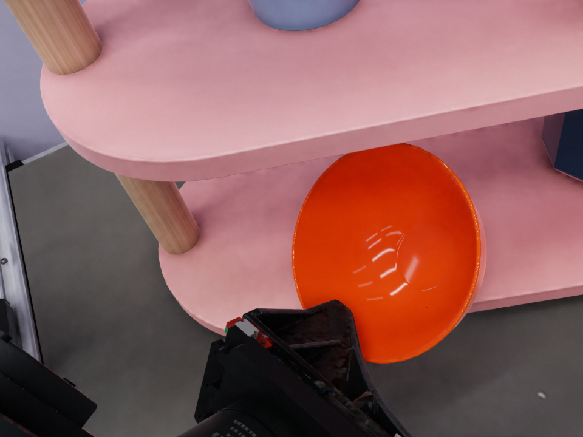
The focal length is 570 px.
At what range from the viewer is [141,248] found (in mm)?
464

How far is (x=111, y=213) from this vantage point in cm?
49.3

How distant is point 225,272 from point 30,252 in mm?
192

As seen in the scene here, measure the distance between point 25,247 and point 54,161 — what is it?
0.10m

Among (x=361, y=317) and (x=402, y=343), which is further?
(x=361, y=317)

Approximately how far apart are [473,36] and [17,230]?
42.2 cm

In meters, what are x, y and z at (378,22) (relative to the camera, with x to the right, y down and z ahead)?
(0.041, -0.092, 0.267)

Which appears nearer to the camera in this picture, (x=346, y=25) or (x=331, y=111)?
(x=331, y=111)

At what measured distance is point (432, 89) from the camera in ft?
0.77

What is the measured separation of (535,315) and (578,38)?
0.648 ft

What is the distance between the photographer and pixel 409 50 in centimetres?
25.1

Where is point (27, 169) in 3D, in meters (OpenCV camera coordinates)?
(-0.253, -0.047, 0.548)

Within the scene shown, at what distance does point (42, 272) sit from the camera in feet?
1.54

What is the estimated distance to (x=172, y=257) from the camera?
41.9 centimetres

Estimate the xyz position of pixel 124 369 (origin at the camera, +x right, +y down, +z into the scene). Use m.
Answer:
(-0.117, 0.106, 0.402)

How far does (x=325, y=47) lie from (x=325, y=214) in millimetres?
107

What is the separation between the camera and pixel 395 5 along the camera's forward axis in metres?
0.27

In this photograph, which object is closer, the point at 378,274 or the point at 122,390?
the point at 378,274

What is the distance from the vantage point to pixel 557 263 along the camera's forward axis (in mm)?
360

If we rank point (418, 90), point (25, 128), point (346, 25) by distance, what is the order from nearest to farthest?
point (418, 90), point (346, 25), point (25, 128)

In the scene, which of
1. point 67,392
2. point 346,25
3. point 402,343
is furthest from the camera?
point 402,343

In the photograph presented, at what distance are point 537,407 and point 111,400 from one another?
10.82 inches

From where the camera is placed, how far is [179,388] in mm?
386
